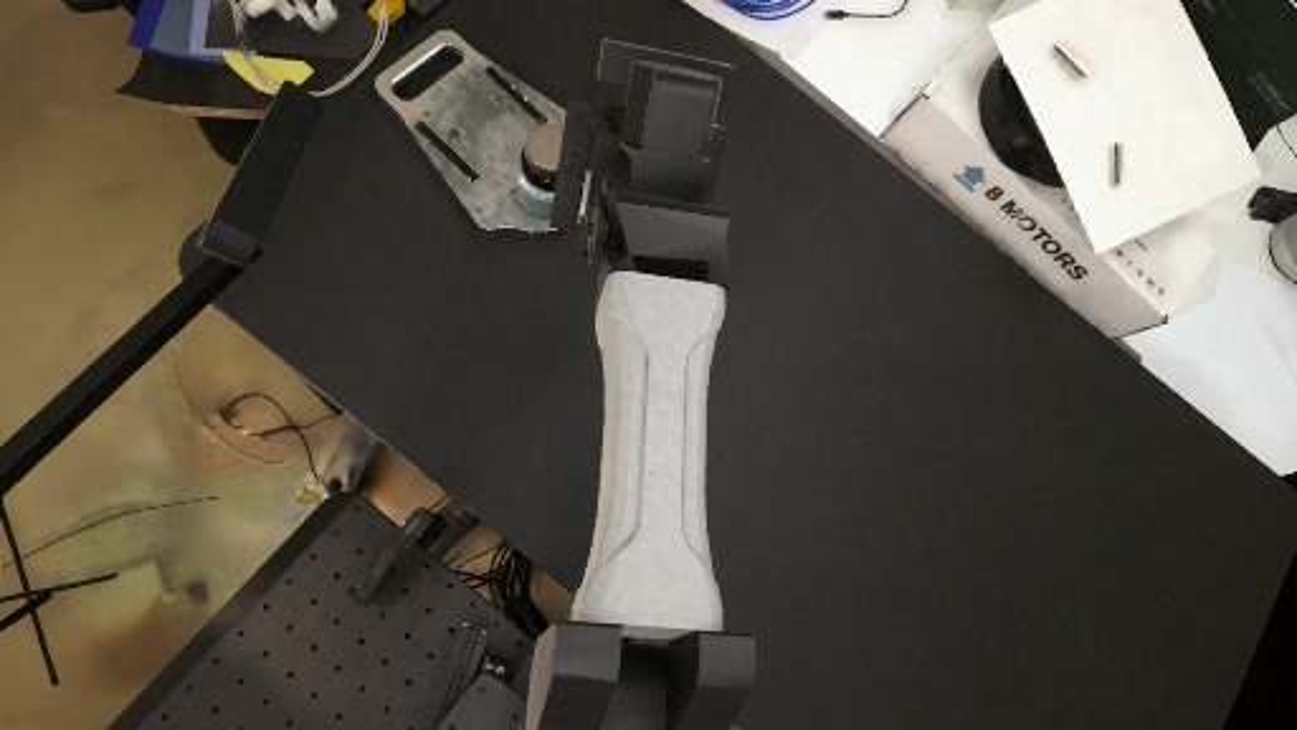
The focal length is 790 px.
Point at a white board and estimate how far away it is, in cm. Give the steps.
Pixel: (1136, 102)
Edge pixels: (1043, 139), (1209, 61)
Size in the image = √((1209 − 1043)² + (139 − 61)²) = 183 px
Real size ≈ 21.7 cm
Distance from the camera = focal length × real size ÷ size in the image = 790 × 21.7 ÷ 183 = 93.7 cm
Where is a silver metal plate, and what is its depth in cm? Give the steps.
Pixel: (457, 122)
Edge pixels: (440, 177), (547, 97)
Size in the image = √((547 − 440)² + (177 − 97)²) = 134 px
Real size ≈ 16.6 cm
Distance from the camera = focal length × real size ÷ size in the image = 790 × 16.6 ÷ 134 = 97.9 cm
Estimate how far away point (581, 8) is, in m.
1.02
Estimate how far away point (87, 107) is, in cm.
158.8
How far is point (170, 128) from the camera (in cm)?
161.2
